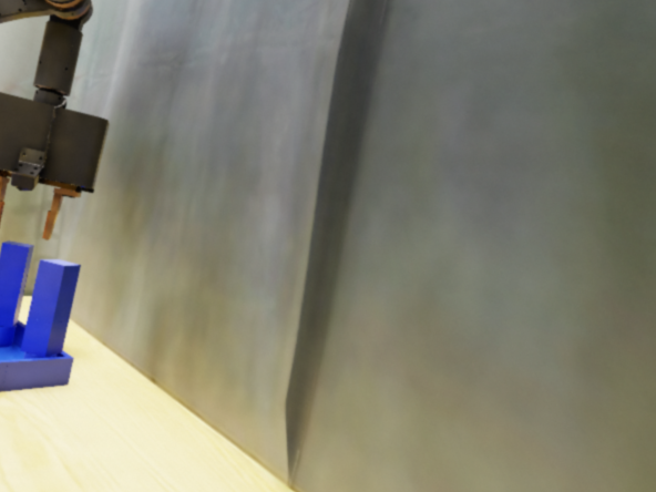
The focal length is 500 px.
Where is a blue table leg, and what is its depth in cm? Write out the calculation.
Position in the image: (7, 291)
Endpoints: (0, 325), (18, 242)
Apparent size = √((18 − 0)² + (325 − 242)²) = 85 px
True size ≈ 10.1 cm
Depth = focal length × true size / apparent size = 500 × 10.1 / 85 = 59.4 cm
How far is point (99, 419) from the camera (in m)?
0.479
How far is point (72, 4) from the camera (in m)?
0.572
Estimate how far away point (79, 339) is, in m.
0.714
